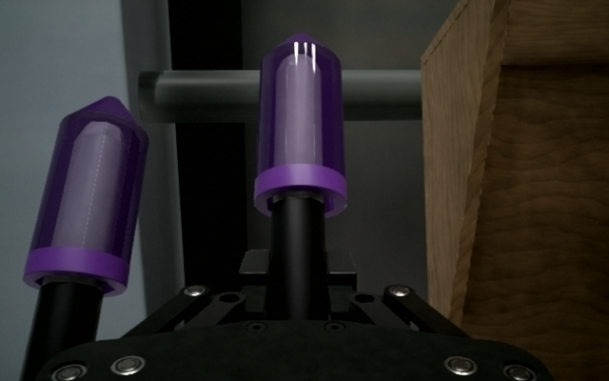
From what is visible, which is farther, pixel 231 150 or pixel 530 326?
pixel 231 150

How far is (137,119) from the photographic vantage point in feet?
1.351

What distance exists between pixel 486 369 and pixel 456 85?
0.369 feet

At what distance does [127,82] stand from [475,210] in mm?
288

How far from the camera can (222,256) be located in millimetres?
604

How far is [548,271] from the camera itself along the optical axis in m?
0.219

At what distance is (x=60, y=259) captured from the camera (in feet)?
0.485

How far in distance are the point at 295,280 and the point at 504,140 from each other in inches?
4.90

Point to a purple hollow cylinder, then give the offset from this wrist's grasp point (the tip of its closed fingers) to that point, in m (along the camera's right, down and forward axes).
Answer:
[296,79], offset (-0.001, -0.062, 0.009)

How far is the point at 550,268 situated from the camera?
0.721 feet

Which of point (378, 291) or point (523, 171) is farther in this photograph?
point (378, 291)

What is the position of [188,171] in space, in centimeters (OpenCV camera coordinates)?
(-14.1, -2.3, 65.9)

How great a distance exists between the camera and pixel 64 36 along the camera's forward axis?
0.367m

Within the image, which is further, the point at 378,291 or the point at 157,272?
the point at 378,291

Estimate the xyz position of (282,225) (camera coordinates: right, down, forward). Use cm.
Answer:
(-0.6, 1.0, 15.6)

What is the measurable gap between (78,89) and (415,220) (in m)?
0.375

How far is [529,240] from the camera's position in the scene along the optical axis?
22.1cm

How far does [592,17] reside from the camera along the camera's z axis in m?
0.183
